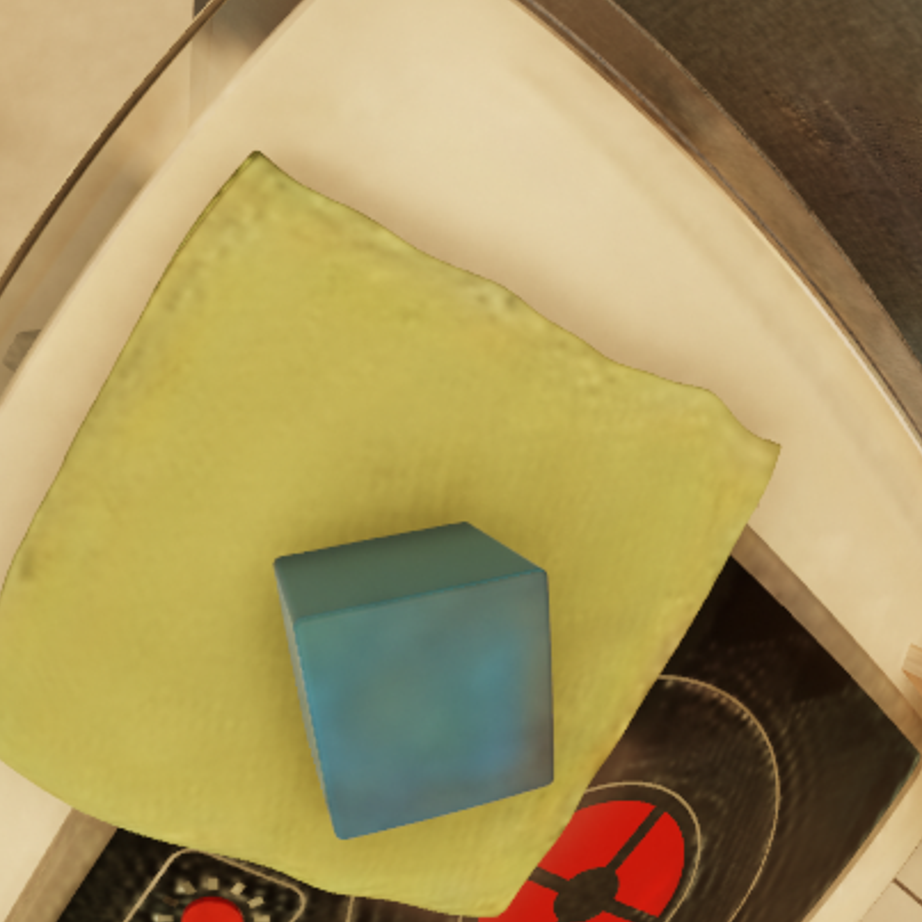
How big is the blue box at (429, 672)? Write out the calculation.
True size ≈ 3.9 cm
Edge pixels: (402, 533), (457, 811)
Size in the image = √((457 − 402)² + (811 − 533)²) = 283 px
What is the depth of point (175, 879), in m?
0.127
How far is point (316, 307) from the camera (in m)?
0.102
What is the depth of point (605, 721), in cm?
12.6
